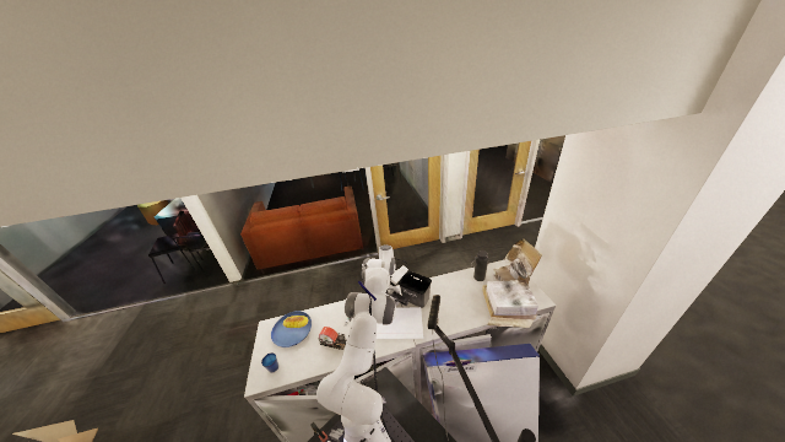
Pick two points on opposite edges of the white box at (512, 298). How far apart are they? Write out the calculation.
Real span ≈ 21.0 cm
Opposite edges: (512, 281), (512, 315)
Span in pixels = 315 − 281 = 34 px
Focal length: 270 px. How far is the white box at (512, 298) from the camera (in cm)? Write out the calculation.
Distance from the camera = focal length × real span ÷ span in pixels = 270 × 21.0 ÷ 34 = 166.8 cm
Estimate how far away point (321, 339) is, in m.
1.52
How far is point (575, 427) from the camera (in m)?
1.98
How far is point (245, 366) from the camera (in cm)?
257.6
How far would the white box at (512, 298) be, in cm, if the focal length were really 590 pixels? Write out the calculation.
Distance from the camera = focal length × real span ÷ span in pixels = 590 × 21.0 ÷ 34 = 364.4 cm
